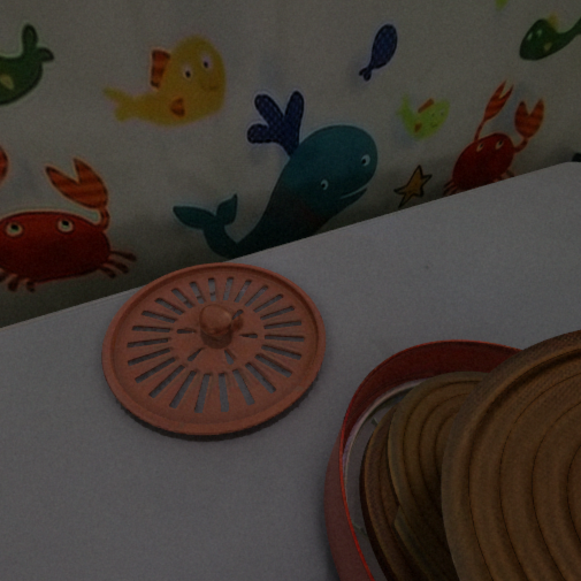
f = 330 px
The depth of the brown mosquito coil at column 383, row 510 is 0.13 m.
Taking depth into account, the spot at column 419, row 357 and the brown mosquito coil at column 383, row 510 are 0.09 m apart.
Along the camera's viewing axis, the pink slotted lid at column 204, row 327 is 0.23 m out.
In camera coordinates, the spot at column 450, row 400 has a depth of 0.17 m.
